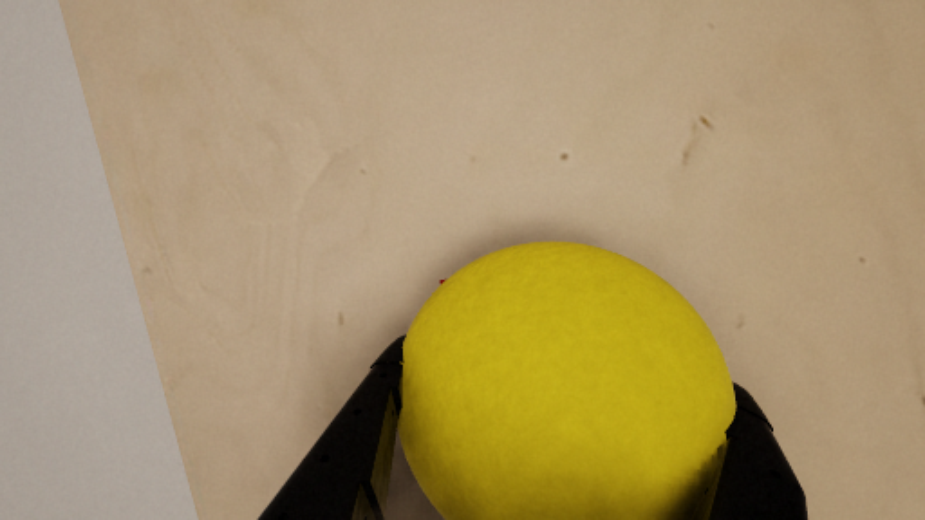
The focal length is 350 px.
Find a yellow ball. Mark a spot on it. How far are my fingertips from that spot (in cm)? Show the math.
Where the fingertips would meet: pixel (468, 342), depth ≈ 9.7 cm
Yellow ball: pixel (647, 410), depth ≈ 6.3 cm
Ahead = object depth - fingertip depth = 6.3 - 9.7 = -3.4 cm
Right of the fingertips ≈ 3.1 cm
Down from the fingertips ≈ 0.4 cm
Distance = √(ahead² + right² + down²) = √((-3.4)² + 3.1² + 0.4²) = 4.6 cm
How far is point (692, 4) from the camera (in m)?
0.094
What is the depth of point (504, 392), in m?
0.066
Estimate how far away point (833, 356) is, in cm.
9.5
